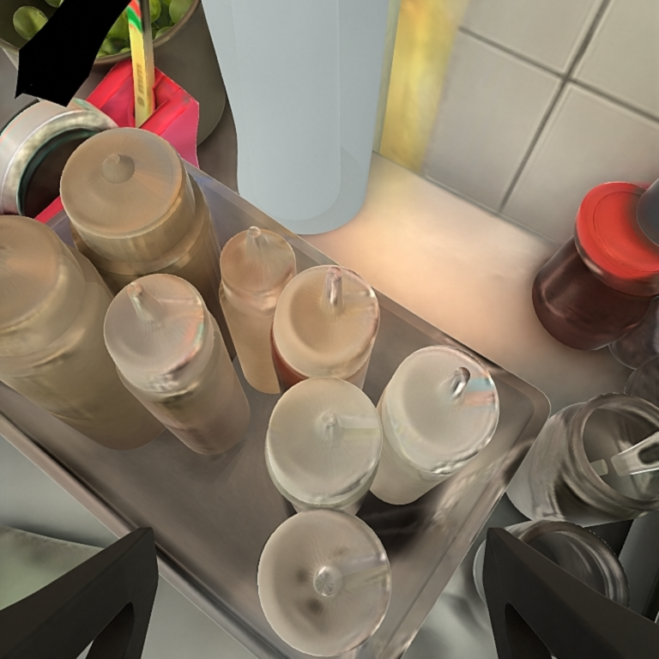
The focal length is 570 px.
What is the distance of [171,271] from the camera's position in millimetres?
262

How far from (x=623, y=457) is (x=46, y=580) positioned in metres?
0.33

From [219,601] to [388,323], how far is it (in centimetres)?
15.2

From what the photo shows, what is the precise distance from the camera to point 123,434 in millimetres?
335

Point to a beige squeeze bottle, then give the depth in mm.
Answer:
[141, 324], 229 mm

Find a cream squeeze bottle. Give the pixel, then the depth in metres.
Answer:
(450,408), 0.219 metres

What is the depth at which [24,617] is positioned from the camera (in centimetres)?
7.7

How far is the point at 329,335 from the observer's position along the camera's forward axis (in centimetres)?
23.4

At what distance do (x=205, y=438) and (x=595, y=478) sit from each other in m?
0.21

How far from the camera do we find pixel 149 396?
24.9 cm

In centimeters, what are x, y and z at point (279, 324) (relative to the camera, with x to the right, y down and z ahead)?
(-2.2, -0.2, 24.3)

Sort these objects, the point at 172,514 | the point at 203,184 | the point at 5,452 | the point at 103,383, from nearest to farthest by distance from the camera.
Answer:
the point at 103,383
the point at 203,184
the point at 172,514
the point at 5,452

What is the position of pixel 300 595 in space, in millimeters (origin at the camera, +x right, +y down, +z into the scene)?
(-10, 92, 195)

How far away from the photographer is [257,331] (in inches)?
11.48

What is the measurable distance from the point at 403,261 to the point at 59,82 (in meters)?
0.43

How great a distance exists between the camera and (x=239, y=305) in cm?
27.8

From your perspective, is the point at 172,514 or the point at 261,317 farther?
the point at 172,514

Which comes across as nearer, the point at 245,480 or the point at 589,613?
the point at 589,613

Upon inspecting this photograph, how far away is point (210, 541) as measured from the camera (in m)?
0.34
